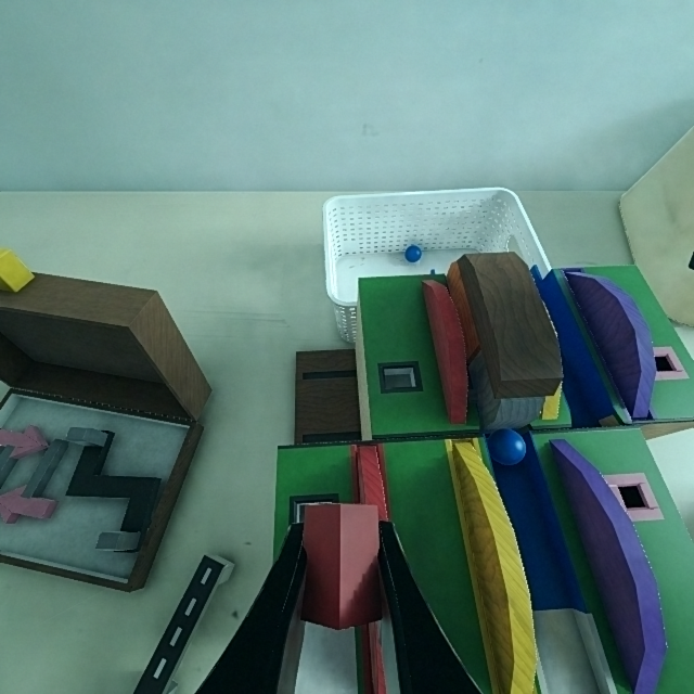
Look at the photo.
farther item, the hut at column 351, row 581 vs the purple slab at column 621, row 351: The purple slab
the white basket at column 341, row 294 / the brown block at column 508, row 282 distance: 237 millimetres
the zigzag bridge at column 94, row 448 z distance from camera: 310 millimetres
